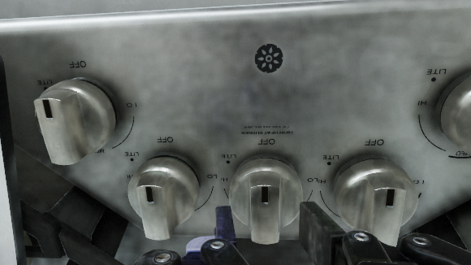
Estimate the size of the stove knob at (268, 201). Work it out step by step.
Physical span ≈ 4.3 cm
Edge pixels: (233, 175), (293, 220)
Span in the image = sqrt((293 - 233)^2 + (220 - 175)^2) = 75 px
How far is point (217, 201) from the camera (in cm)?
23.1
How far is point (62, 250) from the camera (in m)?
0.231
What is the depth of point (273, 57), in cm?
18.7
